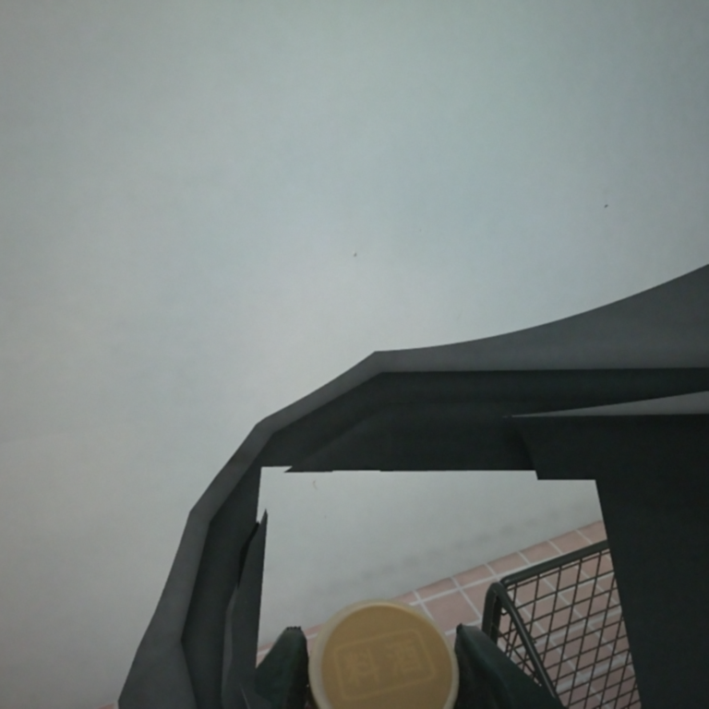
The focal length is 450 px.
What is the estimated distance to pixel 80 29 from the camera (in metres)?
0.24

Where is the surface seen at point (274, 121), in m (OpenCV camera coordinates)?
(-0.053, -0.153, 0.296)

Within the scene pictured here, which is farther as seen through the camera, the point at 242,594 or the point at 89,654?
the point at 89,654

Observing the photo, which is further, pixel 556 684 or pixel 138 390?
pixel 138 390

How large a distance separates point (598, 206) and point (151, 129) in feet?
1.28

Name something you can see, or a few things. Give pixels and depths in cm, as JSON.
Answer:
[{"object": "black wire rack", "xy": [499, 589], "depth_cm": 18.8}]

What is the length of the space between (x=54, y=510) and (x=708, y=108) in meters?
0.68

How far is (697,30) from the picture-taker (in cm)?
41.6

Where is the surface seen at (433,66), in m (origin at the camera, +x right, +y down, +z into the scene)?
(0.057, -0.210, 0.327)

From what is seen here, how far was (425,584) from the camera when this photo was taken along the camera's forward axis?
0.49 meters

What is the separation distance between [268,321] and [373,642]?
10.13 inches

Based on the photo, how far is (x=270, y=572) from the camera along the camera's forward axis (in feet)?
1.31

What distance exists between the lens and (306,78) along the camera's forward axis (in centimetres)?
29.6

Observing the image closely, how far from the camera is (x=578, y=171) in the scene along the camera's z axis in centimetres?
40.8

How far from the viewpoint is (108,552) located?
33.6cm

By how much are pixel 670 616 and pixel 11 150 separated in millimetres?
329

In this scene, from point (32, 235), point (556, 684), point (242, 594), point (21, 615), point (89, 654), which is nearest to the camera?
point (242, 594)

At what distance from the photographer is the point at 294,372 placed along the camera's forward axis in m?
0.35
